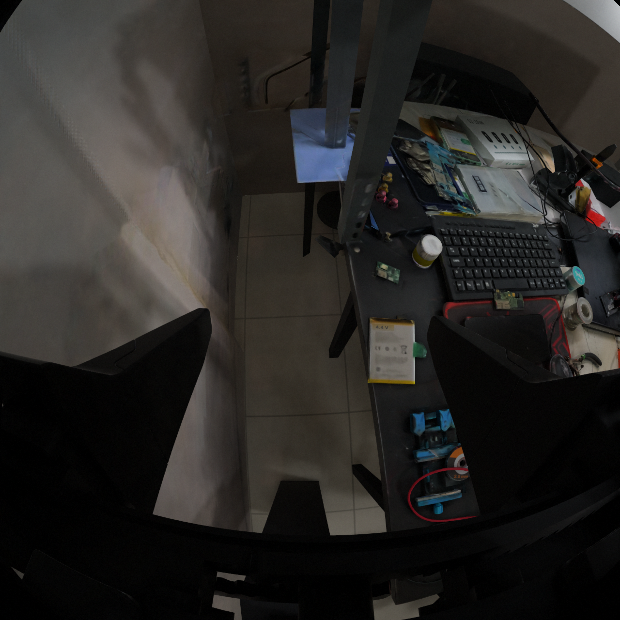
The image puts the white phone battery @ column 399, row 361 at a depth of 38.2cm.
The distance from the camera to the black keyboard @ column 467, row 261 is 41.4cm.
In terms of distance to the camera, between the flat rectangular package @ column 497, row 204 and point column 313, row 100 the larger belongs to point column 313, row 100.
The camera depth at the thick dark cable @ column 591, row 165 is 29.4cm.
